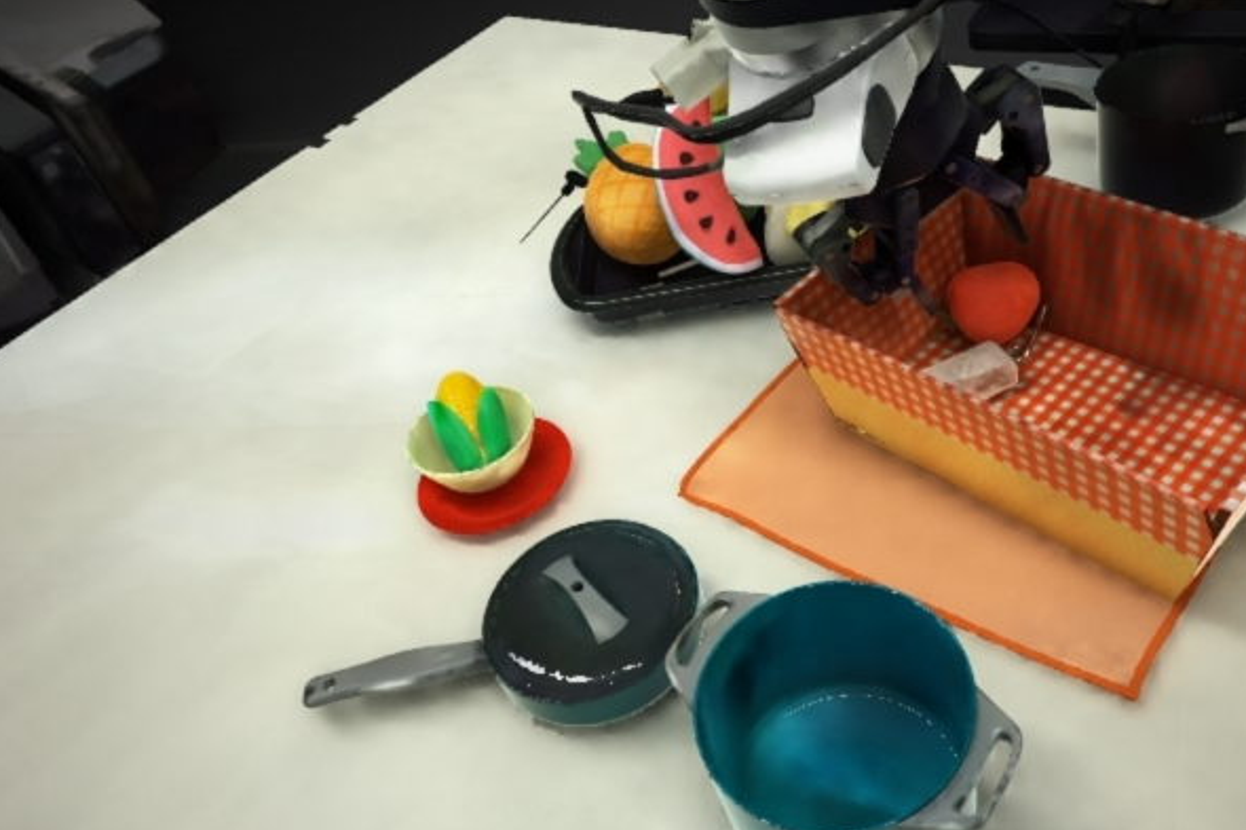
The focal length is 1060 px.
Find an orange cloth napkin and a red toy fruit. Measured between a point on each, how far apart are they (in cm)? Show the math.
Orange cloth napkin: at (776, 442), depth ≈ 64.7 cm
Red toy fruit: at (1008, 303), depth ≈ 62.7 cm
Gap in the image plane ≈ 16.0 cm
Depth gap = 64.7 - 62.7 = 2.0 cm
Straight-line distance = √(gap in the image plane² + depth gap²) = √(16.0² + 2.0²) = 16.1 cm
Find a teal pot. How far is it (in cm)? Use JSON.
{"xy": [866, 691], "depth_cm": 50.9}
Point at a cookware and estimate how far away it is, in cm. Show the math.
Location: (562, 647)
Edge pixels: (512, 688), (666, 534)
Size in pixels = √((666 - 512)² + (688 - 534)²) = 218 px
Real size ≈ 11.0 cm
Depth = focal length · real size / size in pixels = 1060 · 11.0 / 218 = 53.5 cm
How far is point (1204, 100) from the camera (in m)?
0.768
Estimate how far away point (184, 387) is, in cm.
81.3
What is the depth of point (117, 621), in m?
0.641
